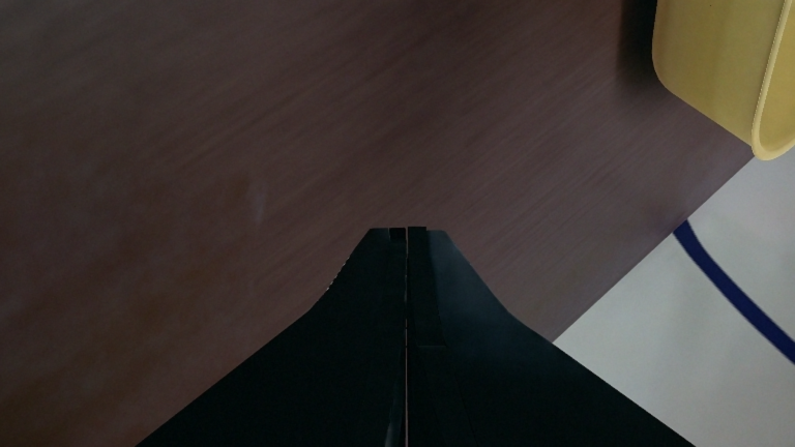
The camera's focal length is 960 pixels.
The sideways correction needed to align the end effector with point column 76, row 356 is 9.3 centimeters to the left.
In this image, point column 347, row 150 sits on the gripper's left.
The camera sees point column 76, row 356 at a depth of 27.3 centimeters.
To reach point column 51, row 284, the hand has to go left.
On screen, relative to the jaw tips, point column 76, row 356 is lower.
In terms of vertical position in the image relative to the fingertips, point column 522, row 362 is further down.
